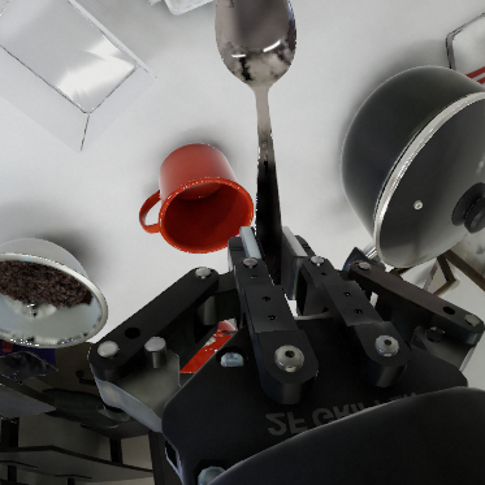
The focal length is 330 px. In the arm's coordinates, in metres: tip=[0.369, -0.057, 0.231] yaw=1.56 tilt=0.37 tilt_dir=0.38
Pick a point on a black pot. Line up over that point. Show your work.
Black pot: pixel (389, 108)
Where the gripper would land: (198, 102)
Error right in the picture: about 0.182 m
Error up in the picture: about 0.018 m
Picture right, in the arm's axes = (cos(yaw), sin(yaw)) = (cos(1.56), sin(1.56)) = (0.011, 1.000)
Picture up, in the arm's axes = (-sin(yaw), cos(yaw)) = (-1.000, 0.011)
Move = error right * picture right + error up * picture up = 0.182 * (0.011, 1.000) + 0.018 * (-1.000, 0.011) = (-0.016, 0.182) m
Target = tip + move = (0.369, -0.057) + (-0.016, 0.182) = (0.353, 0.125) m
Distance to move = sqrt((-0.016)^2 + 0.182^2) = 0.183 m
Lined up before the move (within 0.02 m)? 0.183 >= 0.02, so no
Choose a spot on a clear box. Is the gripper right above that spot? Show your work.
Clear box: pixel (55, 91)
Where the gripper would land: (198, 102)
Error right in the picture: about -0.134 m
Error up in the picture: about 0.033 m
Picture right, in the arm's axes = (cos(yaw), sin(yaw)) = (cos(1.56), sin(1.56)) = (0.011, 1.000)
Picture up, in the arm's axes = (-sin(yaw), cos(yaw)) = (-1.000, 0.011)
Move = error right * picture right + error up * picture up = -0.134 * (0.011, 1.000) + 0.033 * (-1.000, 0.011) = (-0.034, -0.134) m
Target = tip + move = (0.369, -0.057) + (-0.034, -0.134) = (0.335, -0.191) m
Distance to move = sqrt((-0.034)^2 + (-0.134)^2) = 0.138 m
Lined up (within 0.02 m)? 0.138 >= 0.02, so no
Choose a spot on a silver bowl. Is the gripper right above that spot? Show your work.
Silver bowl: pixel (76, 328)
Where the gripper would land: (198, 102)
Error right in the picture: about -0.189 m
Error up in the picture: about -0.271 m
Picture right, in the arm's axes = (cos(yaw), sin(yaw)) = (cos(1.56), sin(1.56)) = (0.011, 1.000)
Picture up, in the arm's axes = (-sin(yaw), cos(yaw)) = (-1.000, 0.011)
Move = error right * picture right + error up * picture up = -0.189 * (0.011, 1.000) + (-0.271) * (-1.000, 0.011) = (0.269, -0.192) m
Target = tip + move = (0.369, -0.057) + (0.269, -0.192) = (0.638, -0.249) m
Distance to move = sqrt(0.269^2 + (-0.192)^2) = 0.330 m
Lined up (within 0.02 m)? 0.330 >= 0.02, so no
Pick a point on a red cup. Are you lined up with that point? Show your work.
Red cup: pixel (189, 173)
Where the gripper would land: (198, 102)
Error right in the picture: about -0.019 m
Error up in the picture: about -0.044 m
Picture right, in the arm's axes = (cos(yaw), sin(yaw)) = (cos(1.56), sin(1.56)) = (0.011, 1.000)
Picture up, in the arm's axes = (-sin(yaw), cos(yaw)) = (-1.000, 0.011)
Move = error right * picture right + error up * picture up = -0.019 * (0.011, 1.000) + (-0.044) * (-1.000, 0.011) = (0.044, -0.019) m
Target = tip + move = (0.369, -0.057) + (0.044, -0.019) = (0.413, -0.076) m
Distance to move = sqrt(0.044^2 + (-0.019)^2) = 0.048 m
Lined up (within 0.02 m)? 0.048 >= 0.02, so no
